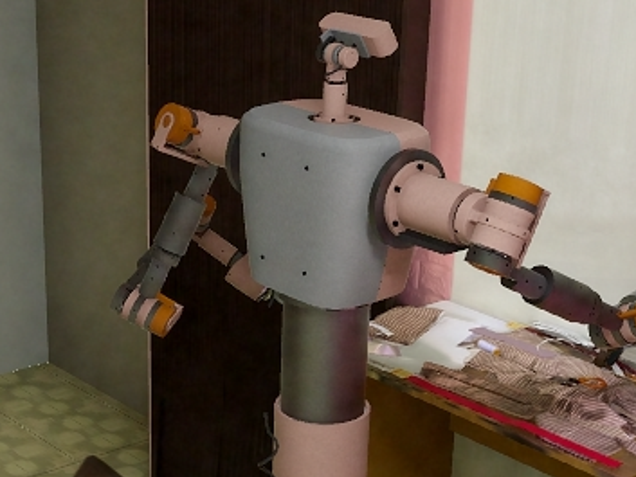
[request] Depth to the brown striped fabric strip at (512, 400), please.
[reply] 278 cm.
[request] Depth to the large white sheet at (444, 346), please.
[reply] 304 cm.
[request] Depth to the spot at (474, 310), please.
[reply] 327 cm.
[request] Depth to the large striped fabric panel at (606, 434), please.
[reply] 264 cm.
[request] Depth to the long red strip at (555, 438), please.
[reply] 261 cm.
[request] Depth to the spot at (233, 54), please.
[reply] 341 cm.
